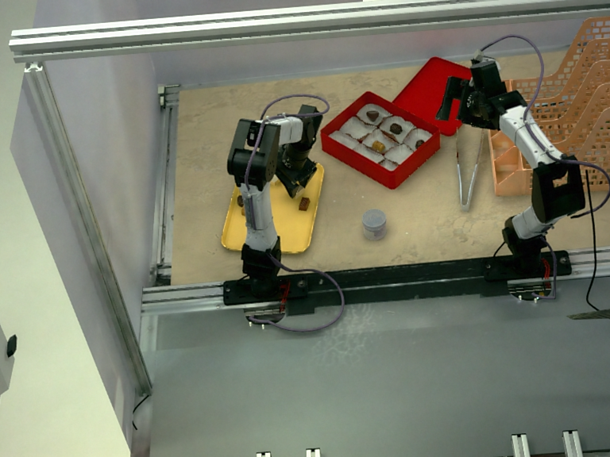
Prompt: Where along the depth axis is the surface at x=297, y=82, counting from the camera?
Response: approximately 3.34 meters

Prompt: Distance of the red box @ x=367, y=168 from camera < 6 meters? Return a boolean.
Response: true

Prompt: As seen in the photo, which lies farther from the camera: the white paper cup @ x=354, y=126 or the surface at x=391, y=349?
Response: the white paper cup @ x=354, y=126

Prompt: Could you estimate how far the surface at x=225, y=132 is from the camera?
Response: approximately 3.24 meters

Prompt: I want to know how far the surface at x=245, y=308 is from the camera.
Response: approximately 2.83 meters

